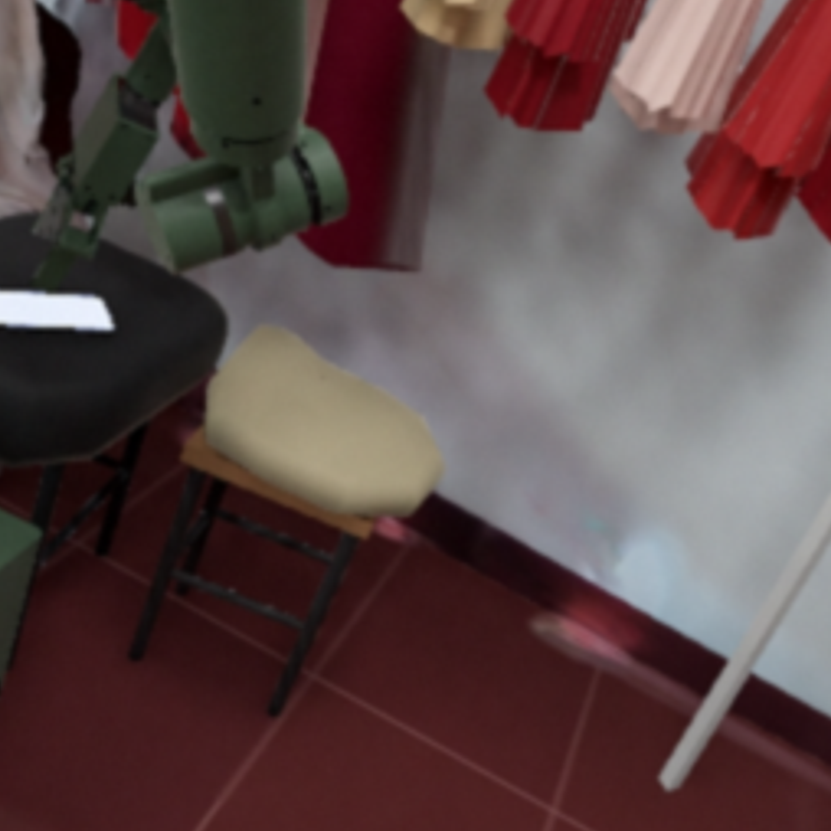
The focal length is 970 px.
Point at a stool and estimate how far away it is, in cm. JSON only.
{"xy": [214, 466], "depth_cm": 115.3}
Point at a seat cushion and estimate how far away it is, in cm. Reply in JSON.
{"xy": [315, 440], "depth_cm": 114.1}
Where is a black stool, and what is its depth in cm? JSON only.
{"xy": [17, 381], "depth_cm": 99.1}
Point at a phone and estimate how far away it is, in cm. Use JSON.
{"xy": [14, 305], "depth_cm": 106.8}
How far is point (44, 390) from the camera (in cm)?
100.0
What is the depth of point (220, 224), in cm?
66.8
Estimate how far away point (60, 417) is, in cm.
101.5
